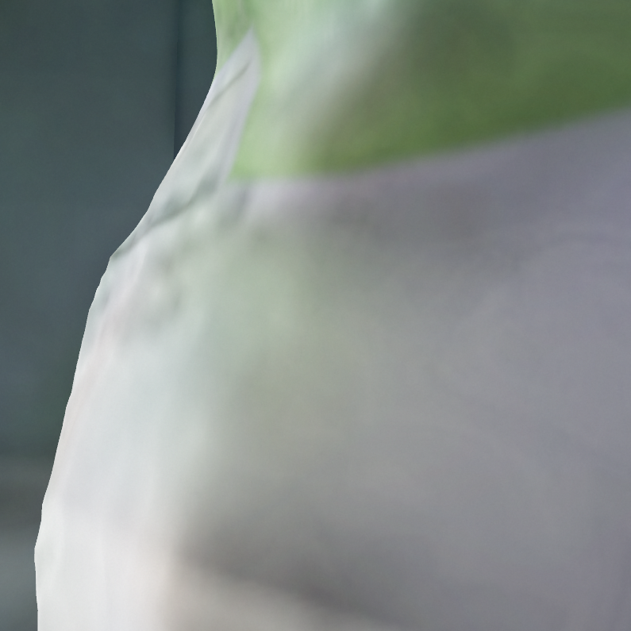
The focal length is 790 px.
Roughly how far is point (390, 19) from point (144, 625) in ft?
0.187

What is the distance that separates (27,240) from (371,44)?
11.1 cm

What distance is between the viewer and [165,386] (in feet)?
0.260

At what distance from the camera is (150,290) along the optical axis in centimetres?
8.9

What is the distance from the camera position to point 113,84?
0.567ft

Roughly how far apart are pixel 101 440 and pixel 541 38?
6.2 cm

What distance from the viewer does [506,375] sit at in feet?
0.178

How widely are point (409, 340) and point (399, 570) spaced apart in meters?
0.016

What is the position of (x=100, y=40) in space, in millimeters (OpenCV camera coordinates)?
(-46, -59, 169)

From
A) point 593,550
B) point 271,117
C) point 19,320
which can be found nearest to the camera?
point 593,550

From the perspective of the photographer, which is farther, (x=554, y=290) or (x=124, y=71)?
(x=124, y=71)

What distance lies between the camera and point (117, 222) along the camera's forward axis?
176 mm

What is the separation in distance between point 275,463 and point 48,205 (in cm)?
11.4

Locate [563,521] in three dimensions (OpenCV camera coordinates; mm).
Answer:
(16, 14, 51)

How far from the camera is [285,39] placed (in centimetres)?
7.9

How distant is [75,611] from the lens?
0.303ft

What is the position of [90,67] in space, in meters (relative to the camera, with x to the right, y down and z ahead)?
(-0.048, -0.053, 0.167)

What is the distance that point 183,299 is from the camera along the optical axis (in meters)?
0.081

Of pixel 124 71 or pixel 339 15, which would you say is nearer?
pixel 339 15

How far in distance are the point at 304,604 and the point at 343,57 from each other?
45 millimetres

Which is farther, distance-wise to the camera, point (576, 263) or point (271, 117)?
point (271, 117)

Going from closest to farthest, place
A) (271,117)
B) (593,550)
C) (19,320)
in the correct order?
(593,550) → (271,117) → (19,320)

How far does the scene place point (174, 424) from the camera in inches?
2.97
